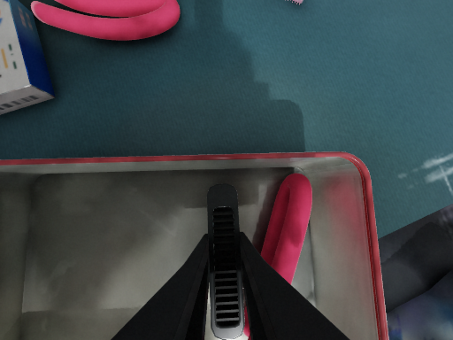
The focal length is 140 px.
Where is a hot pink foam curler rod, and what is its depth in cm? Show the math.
Position in the image: (153, 24)
Opposite edges: (38, 20), (178, 20)
Size in pixels = 178 - 38 = 140 px
Real size ~ 12.8 cm
Depth = focal length * real size / size in pixels = 140 * 12.8 / 140 = 12.8 cm
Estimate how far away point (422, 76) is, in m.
0.14
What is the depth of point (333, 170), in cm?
9.7
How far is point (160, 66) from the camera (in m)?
0.14
